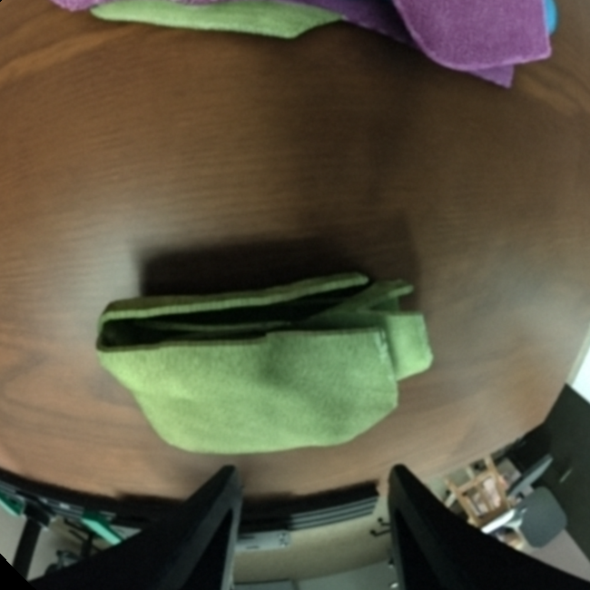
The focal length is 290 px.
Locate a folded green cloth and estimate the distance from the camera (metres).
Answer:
[218, 391], 0.125 metres

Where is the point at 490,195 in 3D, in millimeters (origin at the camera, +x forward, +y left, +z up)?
(155, -132, 66)

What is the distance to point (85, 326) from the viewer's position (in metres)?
0.149

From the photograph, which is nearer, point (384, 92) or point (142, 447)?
point (384, 92)

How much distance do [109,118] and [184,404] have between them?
155mm

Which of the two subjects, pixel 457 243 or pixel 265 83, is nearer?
pixel 265 83

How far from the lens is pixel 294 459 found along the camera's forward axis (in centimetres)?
22.7

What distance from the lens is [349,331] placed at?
114 millimetres

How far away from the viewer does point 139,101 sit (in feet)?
0.350

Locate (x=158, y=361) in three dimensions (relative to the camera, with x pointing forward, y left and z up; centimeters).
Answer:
(10.9, 5.7, -2.8)

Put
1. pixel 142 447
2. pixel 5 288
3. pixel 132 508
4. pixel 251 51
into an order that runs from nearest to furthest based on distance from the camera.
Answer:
pixel 251 51 → pixel 5 288 → pixel 142 447 → pixel 132 508

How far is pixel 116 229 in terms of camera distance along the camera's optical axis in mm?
131

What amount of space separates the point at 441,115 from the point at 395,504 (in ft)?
0.623

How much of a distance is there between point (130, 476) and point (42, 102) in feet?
1.012

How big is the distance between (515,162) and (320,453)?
282 mm

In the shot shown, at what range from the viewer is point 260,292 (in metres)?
0.125

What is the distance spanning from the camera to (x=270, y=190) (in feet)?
0.449

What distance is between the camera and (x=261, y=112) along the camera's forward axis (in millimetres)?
120
